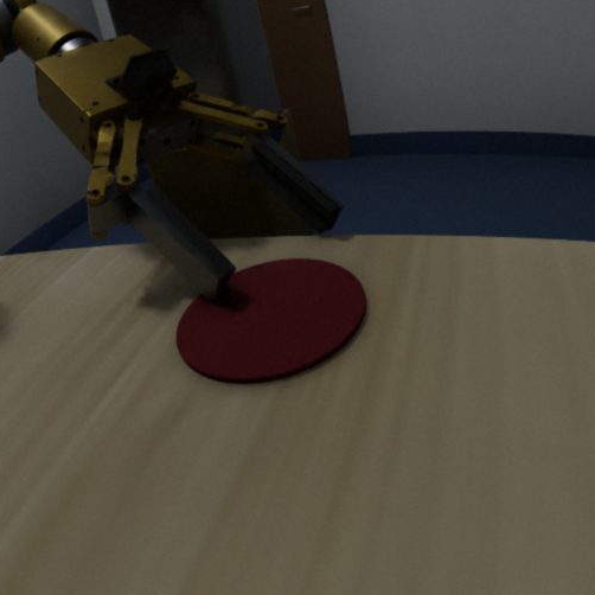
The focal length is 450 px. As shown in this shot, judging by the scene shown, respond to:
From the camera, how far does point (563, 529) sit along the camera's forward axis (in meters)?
0.098

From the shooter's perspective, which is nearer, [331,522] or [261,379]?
[331,522]

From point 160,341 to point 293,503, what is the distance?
0.115 meters

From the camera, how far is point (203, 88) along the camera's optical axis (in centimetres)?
46.9

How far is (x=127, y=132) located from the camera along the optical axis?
9.44 inches

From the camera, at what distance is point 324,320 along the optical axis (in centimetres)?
19.4

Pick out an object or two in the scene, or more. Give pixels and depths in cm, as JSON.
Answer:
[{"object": "red round coaster", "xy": [268, 322], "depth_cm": 20.1}]

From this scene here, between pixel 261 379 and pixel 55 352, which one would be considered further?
pixel 55 352

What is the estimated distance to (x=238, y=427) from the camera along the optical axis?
15.7 cm

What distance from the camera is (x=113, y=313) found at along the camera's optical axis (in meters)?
0.245

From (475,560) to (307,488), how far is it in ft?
0.182

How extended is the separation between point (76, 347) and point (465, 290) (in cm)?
20.0

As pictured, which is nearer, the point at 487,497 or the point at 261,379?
the point at 487,497

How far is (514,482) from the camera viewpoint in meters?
0.115

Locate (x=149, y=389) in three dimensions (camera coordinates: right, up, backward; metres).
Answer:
(-0.063, -0.039, -0.183)

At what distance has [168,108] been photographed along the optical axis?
26.4 cm

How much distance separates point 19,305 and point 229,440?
229 millimetres

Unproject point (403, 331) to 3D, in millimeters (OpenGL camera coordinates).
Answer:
(44, -14, -184)
